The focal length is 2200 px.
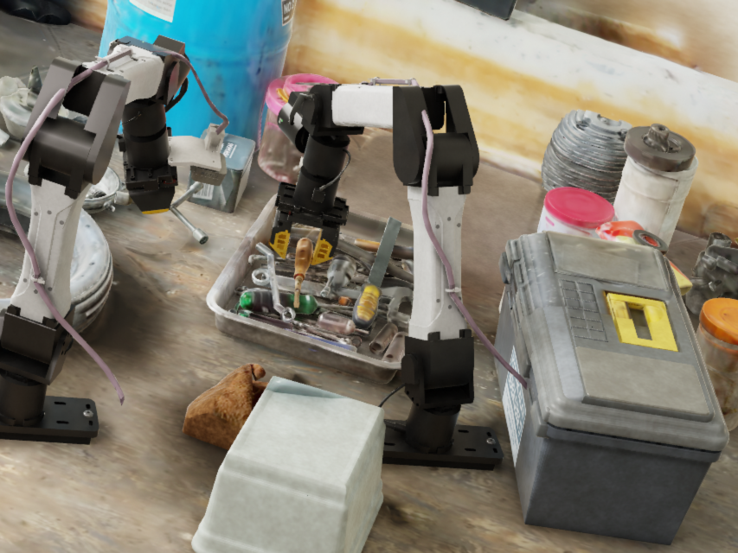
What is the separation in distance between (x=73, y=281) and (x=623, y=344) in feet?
2.352

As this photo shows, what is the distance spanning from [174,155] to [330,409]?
0.426 meters

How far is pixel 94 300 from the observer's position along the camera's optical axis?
2.895 meters

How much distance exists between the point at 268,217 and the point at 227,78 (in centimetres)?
25.8

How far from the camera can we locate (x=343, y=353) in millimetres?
2946

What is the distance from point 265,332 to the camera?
2977 millimetres

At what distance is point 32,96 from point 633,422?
3.694 ft

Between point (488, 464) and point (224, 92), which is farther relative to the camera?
point (224, 92)

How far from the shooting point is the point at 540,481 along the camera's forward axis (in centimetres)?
273.9

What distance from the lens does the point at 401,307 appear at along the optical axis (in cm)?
315.7

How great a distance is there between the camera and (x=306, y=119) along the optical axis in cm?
297.5

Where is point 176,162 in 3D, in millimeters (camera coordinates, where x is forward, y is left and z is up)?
(2843, 248, 147)

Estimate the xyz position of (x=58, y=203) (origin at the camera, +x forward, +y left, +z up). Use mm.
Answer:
(2544, 358, 84)

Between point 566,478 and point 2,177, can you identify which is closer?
point 566,478

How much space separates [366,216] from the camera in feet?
10.773

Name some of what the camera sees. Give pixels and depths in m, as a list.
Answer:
- flat file (364, 303): 3.053 m
- grey plastic container (284, 496): 2.538 m
- brown handled screwdriver (300, 269): 3.079 m
- grey toolbox (632, 468): 2.732 m

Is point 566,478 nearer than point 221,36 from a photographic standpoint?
Yes

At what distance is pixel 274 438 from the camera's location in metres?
2.579
